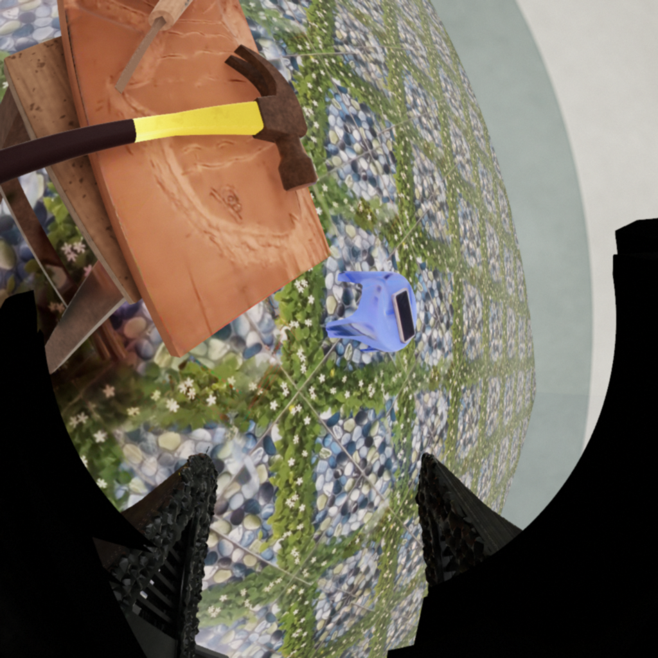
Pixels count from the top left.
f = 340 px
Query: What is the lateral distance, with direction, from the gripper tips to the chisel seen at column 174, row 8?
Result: left by 11.2 cm
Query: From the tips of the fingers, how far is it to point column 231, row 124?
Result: roughly 23.0 cm
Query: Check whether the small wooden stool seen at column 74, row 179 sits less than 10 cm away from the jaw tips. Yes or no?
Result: no
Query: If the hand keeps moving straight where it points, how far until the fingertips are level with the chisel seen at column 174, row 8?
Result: roughly 17.7 cm
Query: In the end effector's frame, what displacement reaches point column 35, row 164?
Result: left by 16.1 cm, then up by 11.6 cm, then forward by 8.0 cm
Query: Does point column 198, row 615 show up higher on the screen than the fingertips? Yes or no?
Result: no
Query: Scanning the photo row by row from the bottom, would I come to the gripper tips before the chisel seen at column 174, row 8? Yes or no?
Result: yes
